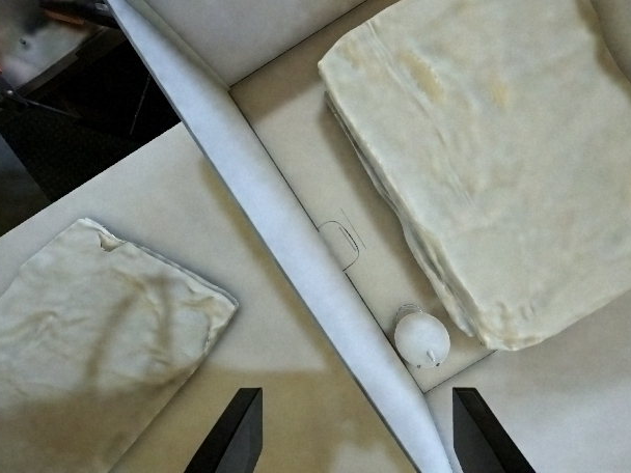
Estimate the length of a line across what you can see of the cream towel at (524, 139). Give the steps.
Physical size: about 20.6 cm
Opposite edges: (400, 211), (628, 81)
Apparent size = sqrt((628 - 400)^2 + (211 - 81)^2) = 262 px
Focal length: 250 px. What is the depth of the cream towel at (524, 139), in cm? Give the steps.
Depth = focal length * physical size / apparent size = 250 * 20.6 / 262 = 19.7 cm
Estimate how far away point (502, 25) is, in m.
0.19
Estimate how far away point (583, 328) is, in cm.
24.8
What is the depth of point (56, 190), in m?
1.15
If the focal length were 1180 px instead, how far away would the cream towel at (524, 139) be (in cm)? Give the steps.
Depth = focal length * physical size / apparent size = 1180 * 20.6 / 262 = 92.8 cm
